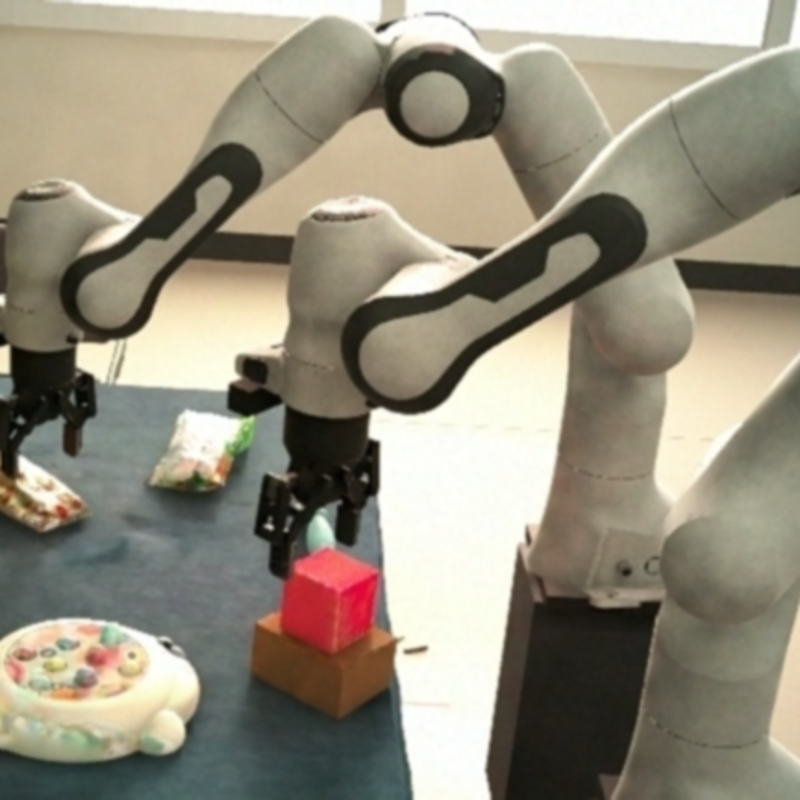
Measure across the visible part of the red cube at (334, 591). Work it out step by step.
Real size ≈ 9.3 cm
Edge pixels: (310, 642), (351, 559)
Size in the image = √((351 − 310)² + (642 − 559)²) = 93 px
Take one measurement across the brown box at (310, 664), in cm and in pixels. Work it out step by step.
Real size ≈ 14.2 cm
Edge pixels: (252, 654), (390, 679)
Size in the image = √((390 − 252)² + (679 − 654)²) = 140 px
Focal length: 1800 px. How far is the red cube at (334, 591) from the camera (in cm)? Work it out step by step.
Distance from the camera = focal length × real size ÷ size in the image = 1800 × 9.3 ÷ 93 = 180.0 cm
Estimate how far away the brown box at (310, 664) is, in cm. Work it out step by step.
Distance from the camera = focal length × real size ÷ size in the image = 1800 × 14.2 ÷ 140 = 182.6 cm
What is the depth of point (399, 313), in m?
1.383
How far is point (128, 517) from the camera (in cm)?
213.1
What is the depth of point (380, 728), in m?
1.769
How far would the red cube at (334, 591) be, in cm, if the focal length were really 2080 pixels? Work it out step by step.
Distance from the camera = focal length × real size ÷ size in the image = 2080 × 9.3 ÷ 93 = 208.0 cm
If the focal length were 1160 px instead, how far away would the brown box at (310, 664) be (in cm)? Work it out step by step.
Distance from the camera = focal length × real size ÷ size in the image = 1160 × 14.2 ÷ 140 = 117.7 cm
